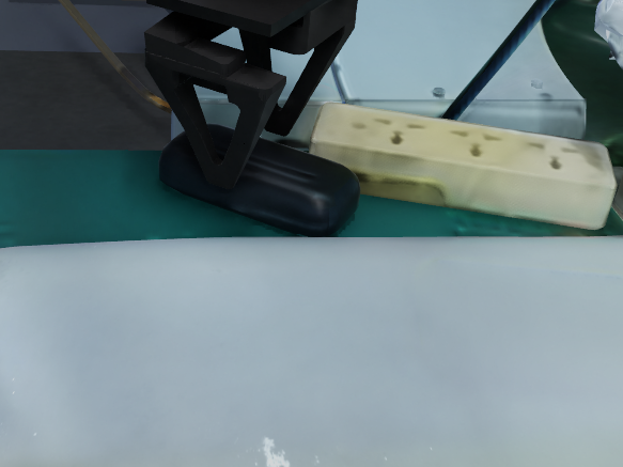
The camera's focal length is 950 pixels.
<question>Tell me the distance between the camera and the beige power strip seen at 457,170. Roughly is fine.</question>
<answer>0.52m.</answer>
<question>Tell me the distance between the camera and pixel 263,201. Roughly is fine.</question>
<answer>0.49m.</answer>
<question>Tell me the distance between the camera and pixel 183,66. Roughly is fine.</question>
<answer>0.44m.</answer>
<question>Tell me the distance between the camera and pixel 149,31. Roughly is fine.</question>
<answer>0.44m.</answer>
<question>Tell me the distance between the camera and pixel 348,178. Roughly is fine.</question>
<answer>0.50m.</answer>
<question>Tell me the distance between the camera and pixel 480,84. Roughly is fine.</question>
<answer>0.56m.</answer>
